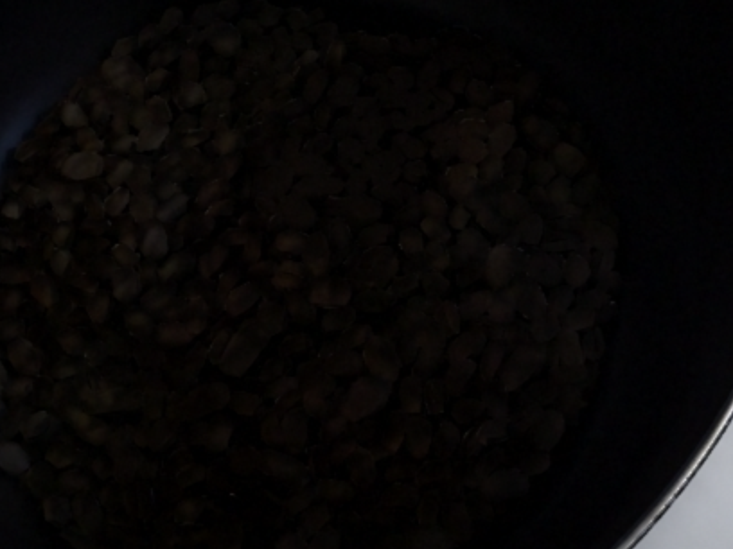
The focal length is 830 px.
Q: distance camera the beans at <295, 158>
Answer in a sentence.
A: Measured from the camera, the beans at <295, 158> is 259 millimetres away.
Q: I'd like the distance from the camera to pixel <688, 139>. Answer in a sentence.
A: Pixel <688, 139> lies at roughly 214 millimetres from the camera.
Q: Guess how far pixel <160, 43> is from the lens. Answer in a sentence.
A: The camera is separated from pixel <160, 43> by 288 millimetres.
